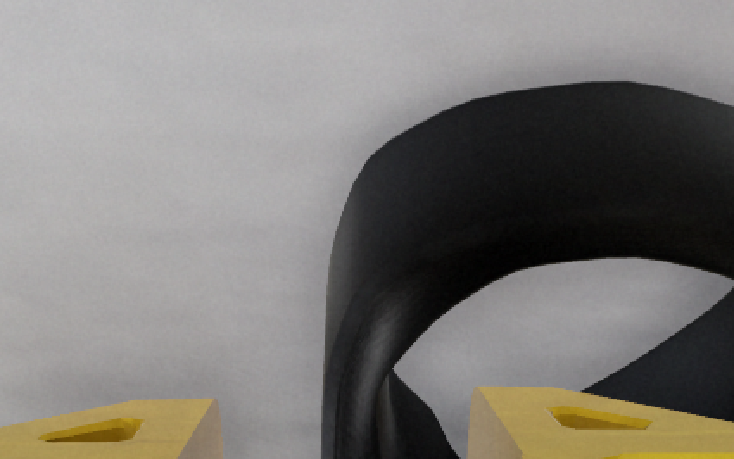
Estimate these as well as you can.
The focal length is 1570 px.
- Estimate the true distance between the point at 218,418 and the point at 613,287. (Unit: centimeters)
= 3.1
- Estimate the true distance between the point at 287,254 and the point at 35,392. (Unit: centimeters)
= 2.6
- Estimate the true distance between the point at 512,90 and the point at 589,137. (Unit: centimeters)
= 0.9
